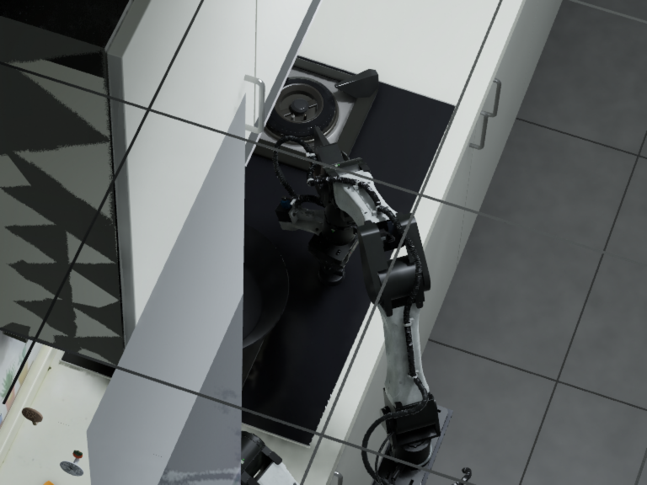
Work out which of the burner grate @ <355, 85> and the point at <163, 329> is closer to the camera.
Answer: The point at <163, 329>
Checking: how far is the grey speckled disc @ <69, 466> from my camera right now?
Answer: 3.64 m
What's the range from the camera to the point at <167, 103>?
Answer: 3.05 m
Which is farther from the spot the photo was taken from, the point at <121, 181> or the point at <606, 30>?
Answer: The point at <606, 30>
